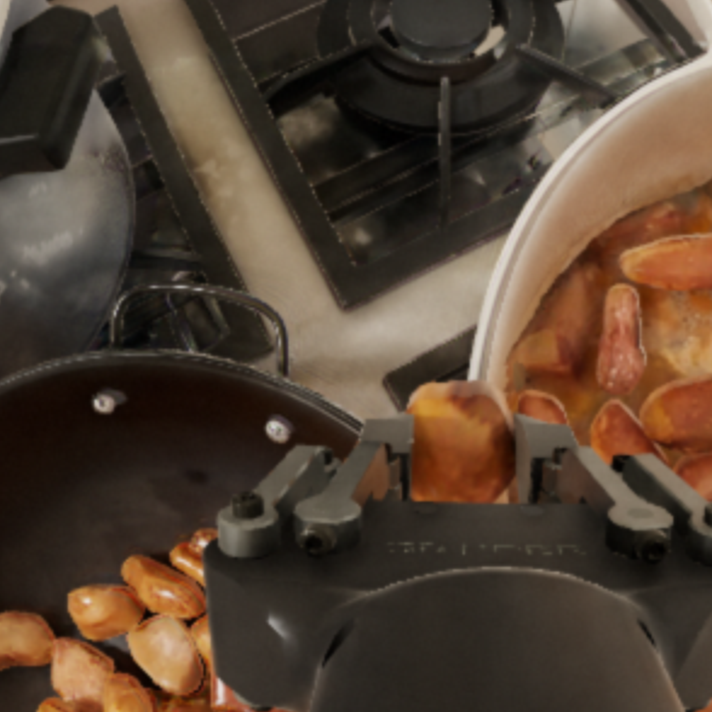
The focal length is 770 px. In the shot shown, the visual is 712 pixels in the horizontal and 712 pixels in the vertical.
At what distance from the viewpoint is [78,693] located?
348 millimetres

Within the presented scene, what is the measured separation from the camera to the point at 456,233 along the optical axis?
0.442m

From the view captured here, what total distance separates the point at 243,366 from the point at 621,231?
0.665 feet

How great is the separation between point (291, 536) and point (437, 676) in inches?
2.36

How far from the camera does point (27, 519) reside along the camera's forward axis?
371 mm

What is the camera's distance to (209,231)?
45.7cm

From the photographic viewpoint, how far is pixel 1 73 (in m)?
0.264

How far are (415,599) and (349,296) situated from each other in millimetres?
353

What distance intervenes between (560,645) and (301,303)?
37.7 centimetres

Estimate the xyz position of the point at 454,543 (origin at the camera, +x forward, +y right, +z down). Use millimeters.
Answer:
(126, 16, 32)

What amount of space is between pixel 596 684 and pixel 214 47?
50.3cm

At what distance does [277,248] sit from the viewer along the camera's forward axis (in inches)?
17.89

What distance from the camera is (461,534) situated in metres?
0.130

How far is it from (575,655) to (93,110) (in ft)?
1.222

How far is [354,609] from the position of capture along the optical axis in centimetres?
9.8

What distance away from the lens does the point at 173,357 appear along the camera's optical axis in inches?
12.48

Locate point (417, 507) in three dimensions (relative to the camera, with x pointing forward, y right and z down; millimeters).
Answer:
(141, 11, 28)

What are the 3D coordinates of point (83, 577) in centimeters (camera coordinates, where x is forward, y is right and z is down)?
(38.3, -14.6, 11.8)
